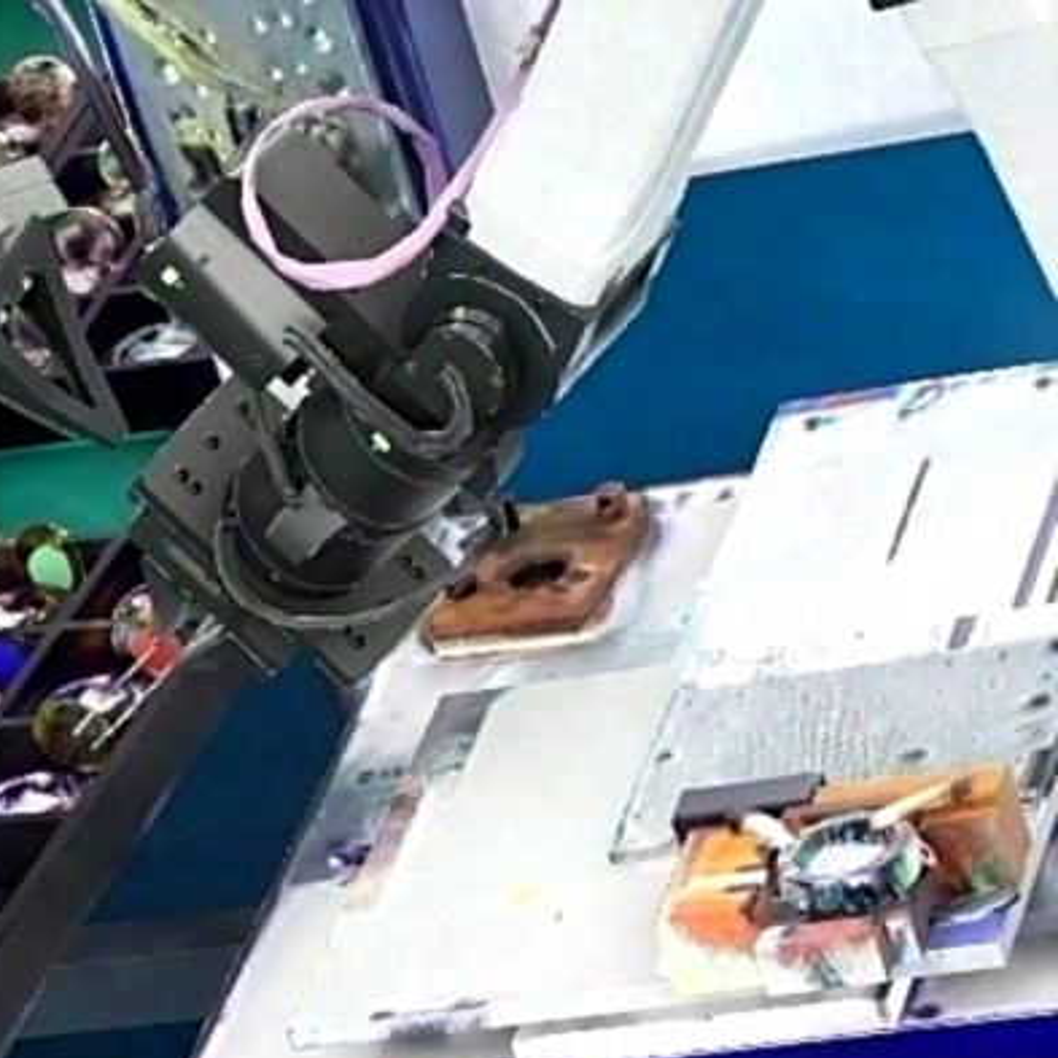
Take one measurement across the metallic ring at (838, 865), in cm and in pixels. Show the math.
Real size ≈ 5.2 cm
Edges: (778, 879), (928, 846)
Apparent size = √((928 − 778)² + (879 − 846)²) = 154 px
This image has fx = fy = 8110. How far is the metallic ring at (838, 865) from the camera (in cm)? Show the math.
Depth = focal length × real size / apparent size = 8110 × 5.2 / 154 = 273.8 cm
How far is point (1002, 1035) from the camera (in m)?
2.76
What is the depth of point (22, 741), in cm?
297.6
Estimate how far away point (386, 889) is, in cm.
289.4
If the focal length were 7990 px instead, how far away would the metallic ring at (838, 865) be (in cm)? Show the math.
Depth = focal length × real size / apparent size = 7990 × 5.2 / 154 = 269.8 cm
